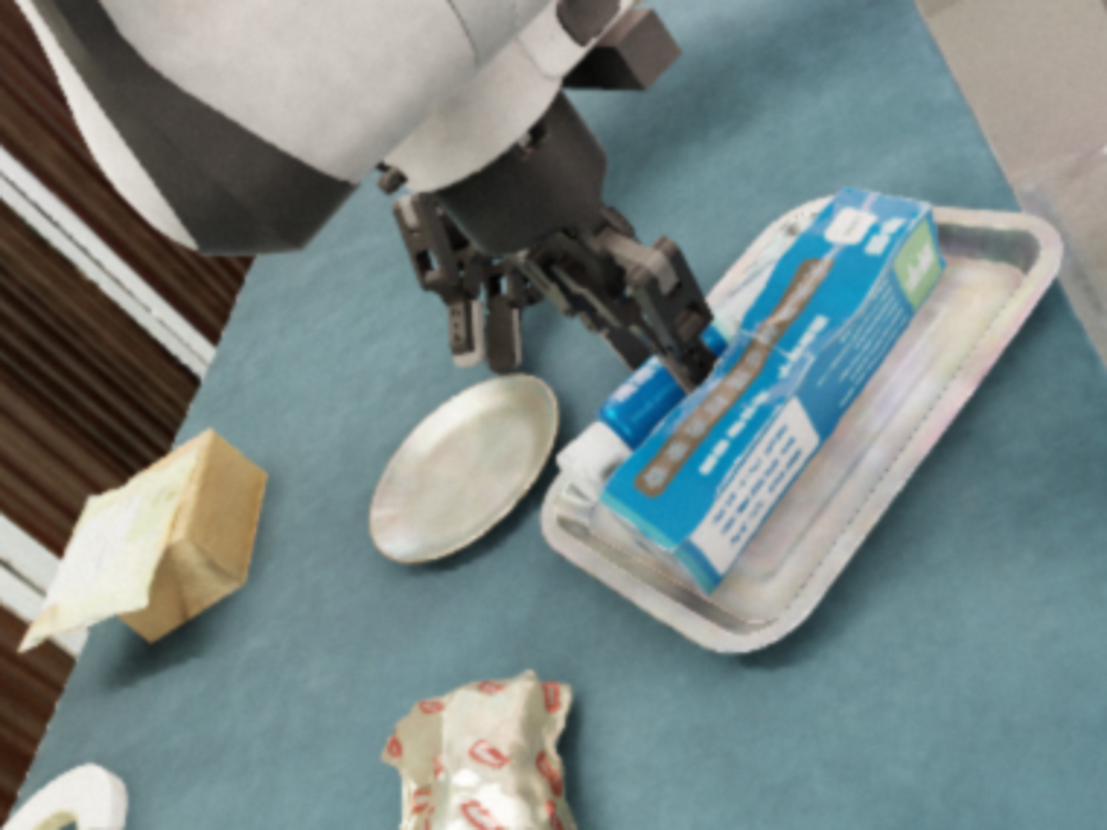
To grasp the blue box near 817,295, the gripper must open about six centimetres.
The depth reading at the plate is sixty-nine centimetres.
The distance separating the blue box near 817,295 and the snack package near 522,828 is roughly twenty-six centimetres.
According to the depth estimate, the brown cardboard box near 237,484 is eighty centimetres from the camera.
